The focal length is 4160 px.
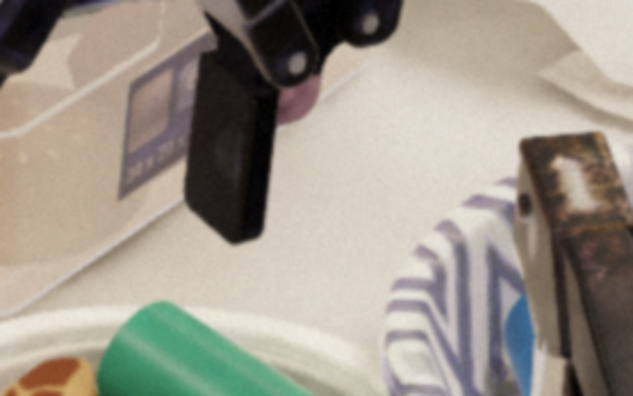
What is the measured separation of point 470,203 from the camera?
997mm

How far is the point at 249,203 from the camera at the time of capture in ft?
2.873

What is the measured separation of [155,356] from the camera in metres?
0.959

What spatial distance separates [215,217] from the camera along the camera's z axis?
2.906 ft

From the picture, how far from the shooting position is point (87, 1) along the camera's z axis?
82.2 centimetres

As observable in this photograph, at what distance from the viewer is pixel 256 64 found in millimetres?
863

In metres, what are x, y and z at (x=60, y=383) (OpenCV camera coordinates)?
(-0.060, 0.043, 0.971)

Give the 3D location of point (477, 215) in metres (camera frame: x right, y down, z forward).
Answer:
(0.038, 0.004, 0.993)

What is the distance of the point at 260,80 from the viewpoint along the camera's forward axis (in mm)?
864

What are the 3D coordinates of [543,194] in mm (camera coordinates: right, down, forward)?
(40, -1, 733)

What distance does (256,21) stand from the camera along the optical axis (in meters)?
0.846

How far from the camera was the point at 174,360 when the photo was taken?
3.138ft
